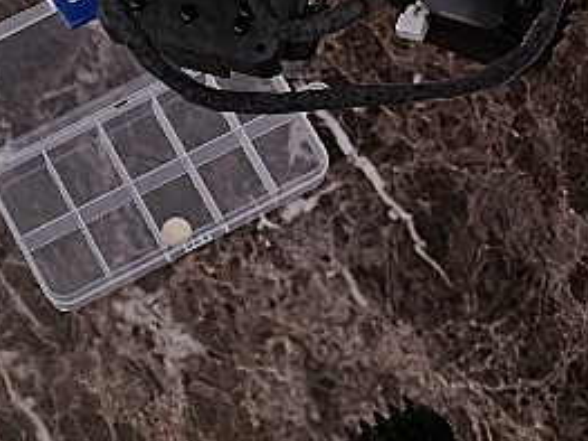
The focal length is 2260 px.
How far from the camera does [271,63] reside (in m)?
0.739

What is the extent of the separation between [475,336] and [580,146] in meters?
0.093

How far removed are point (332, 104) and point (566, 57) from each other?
0.318 meters

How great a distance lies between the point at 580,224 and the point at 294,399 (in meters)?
0.138

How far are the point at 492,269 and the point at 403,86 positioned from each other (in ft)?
0.878

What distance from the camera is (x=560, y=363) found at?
90.7cm

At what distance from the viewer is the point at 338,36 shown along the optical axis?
954 mm

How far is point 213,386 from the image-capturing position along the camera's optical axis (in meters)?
0.902

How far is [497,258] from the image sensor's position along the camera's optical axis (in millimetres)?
922

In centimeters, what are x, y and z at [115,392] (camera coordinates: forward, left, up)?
(90.0, 7.1, -6.9)

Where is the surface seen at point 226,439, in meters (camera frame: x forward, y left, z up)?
(0.894, 0.026, -0.087)

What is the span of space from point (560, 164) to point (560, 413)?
0.105 m

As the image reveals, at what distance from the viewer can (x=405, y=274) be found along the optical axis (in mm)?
919

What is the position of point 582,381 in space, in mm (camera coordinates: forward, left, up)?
(905, -114, -64)

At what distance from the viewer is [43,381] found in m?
0.901

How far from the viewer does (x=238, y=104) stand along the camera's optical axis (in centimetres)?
63.9

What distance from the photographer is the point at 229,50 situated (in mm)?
739
